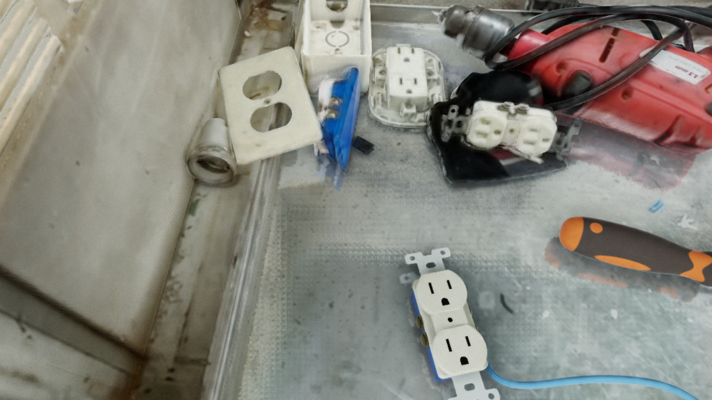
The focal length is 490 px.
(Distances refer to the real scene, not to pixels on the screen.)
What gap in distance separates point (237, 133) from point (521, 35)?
0.833 feet

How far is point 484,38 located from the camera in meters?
0.430

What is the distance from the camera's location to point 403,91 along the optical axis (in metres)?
0.428

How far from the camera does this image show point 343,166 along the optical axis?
0.401 metres

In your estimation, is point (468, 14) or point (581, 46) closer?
point (581, 46)

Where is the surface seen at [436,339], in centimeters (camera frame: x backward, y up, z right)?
(-31.1, -8.9, 5.1)

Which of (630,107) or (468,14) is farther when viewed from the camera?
(468,14)

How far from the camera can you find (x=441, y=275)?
33.4cm

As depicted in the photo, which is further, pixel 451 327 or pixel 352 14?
pixel 352 14

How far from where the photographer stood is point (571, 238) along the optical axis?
355mm

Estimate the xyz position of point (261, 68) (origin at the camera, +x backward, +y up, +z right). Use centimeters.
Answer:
(-43.5, 11.7, -8.4)

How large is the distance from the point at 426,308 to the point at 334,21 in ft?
1.055

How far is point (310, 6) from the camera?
490mm

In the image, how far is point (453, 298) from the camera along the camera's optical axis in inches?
12.81

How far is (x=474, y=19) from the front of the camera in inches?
17.01

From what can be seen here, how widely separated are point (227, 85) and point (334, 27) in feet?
0.450

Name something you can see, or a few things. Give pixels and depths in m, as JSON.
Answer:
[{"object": "red drill", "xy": [592, 89], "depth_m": 0.395}, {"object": "blue outlet", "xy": [330, 94], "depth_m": 0.409}, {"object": "white outlet", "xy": [409, 95], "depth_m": 0.426}, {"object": "pipe fitting", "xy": [221, 167], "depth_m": 0.414}, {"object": "cream outlet", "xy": [509, 123], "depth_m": 0.396}, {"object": "cream cover plate", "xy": [291, 136], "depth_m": 0.389}]

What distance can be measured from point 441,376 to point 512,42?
293mm
